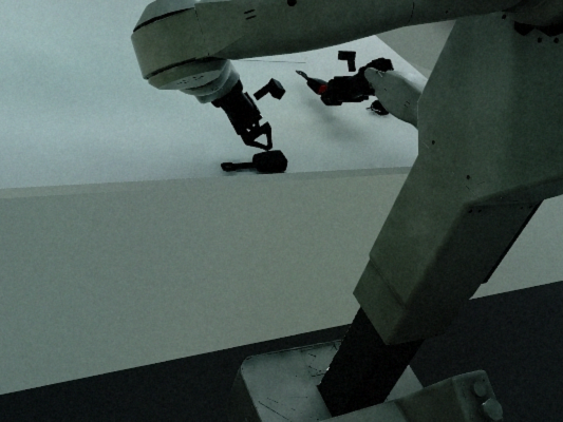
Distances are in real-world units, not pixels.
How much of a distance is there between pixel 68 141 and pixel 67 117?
9.9cm

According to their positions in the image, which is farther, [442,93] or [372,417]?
[372,417]

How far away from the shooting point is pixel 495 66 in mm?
943

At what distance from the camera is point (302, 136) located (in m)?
1.562

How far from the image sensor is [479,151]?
983 mm

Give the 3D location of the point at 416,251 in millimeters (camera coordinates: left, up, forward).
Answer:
(-258, -78, 1131)

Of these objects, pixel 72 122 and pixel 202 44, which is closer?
pixel 202 44

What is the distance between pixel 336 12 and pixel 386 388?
1011 millimetres

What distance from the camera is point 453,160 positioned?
1.034 metres

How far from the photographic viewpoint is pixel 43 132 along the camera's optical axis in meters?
1.268

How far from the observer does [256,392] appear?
1.482 metres

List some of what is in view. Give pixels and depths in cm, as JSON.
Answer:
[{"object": "black seat belt buckle", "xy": [316, 85], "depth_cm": 167.3}]

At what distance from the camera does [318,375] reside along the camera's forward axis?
1581 millimetres

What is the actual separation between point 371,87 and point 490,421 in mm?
803

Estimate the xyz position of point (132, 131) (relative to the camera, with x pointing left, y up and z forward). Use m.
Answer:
(0.349, 0.187, 1.365)

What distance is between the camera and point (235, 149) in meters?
1.424

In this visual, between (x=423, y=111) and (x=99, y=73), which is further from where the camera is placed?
(x=99, y=73)

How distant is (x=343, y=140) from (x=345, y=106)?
0.216 metres
